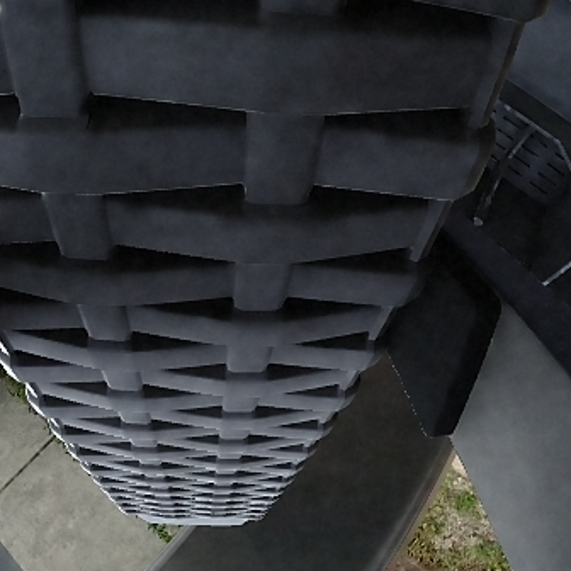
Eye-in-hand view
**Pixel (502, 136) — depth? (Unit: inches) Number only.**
10.6

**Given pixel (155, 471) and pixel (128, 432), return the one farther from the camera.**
pixel (155, 471)

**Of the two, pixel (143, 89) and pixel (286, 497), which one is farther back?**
pixel (286, 497)

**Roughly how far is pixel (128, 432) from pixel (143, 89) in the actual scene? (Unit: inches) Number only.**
3.0

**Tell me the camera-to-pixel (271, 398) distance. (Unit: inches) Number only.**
3.3

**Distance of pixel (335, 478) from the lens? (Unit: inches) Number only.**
14.7

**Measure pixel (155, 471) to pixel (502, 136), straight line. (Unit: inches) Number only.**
9.9

